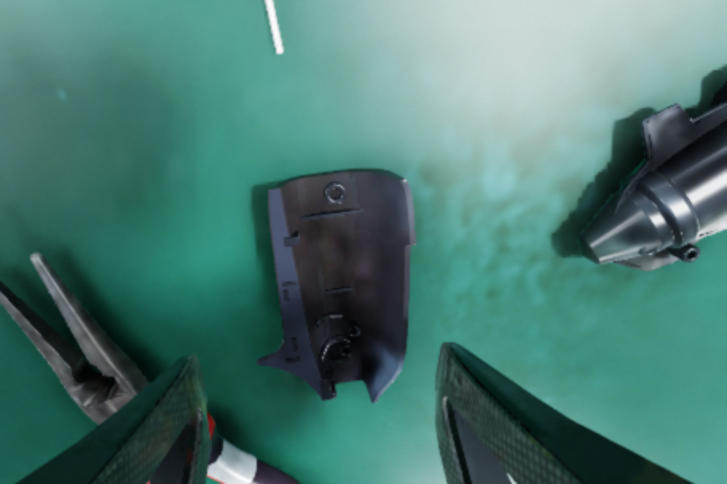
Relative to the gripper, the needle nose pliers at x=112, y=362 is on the left.
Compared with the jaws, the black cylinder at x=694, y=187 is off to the right.
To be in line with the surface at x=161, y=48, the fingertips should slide 1.3 inches to the left.
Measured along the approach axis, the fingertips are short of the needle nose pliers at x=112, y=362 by 0.9 inches.
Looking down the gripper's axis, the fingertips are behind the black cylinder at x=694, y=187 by 0.9 inches.
